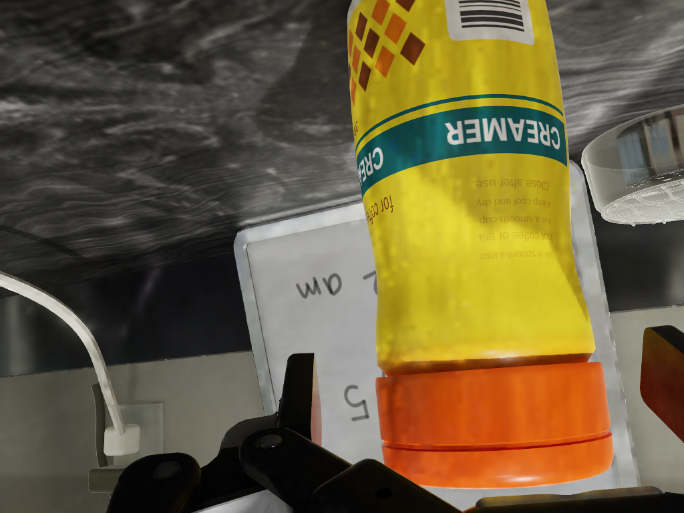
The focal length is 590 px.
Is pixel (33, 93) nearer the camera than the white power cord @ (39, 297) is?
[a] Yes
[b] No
[a] Yes
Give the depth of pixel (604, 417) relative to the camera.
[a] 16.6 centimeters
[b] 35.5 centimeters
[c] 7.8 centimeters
[a] 16.6 centimeters
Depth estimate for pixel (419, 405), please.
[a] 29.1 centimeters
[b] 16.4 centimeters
[b] 16.4 centimeters
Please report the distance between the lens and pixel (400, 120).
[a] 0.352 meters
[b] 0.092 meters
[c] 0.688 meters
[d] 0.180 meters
[d] 0.180 meters
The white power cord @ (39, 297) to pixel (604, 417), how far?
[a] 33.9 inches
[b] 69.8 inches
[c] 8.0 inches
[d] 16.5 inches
[d] 16.5 inches
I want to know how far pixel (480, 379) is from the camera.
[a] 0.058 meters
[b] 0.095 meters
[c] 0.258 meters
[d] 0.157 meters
[d] 0.157 meters
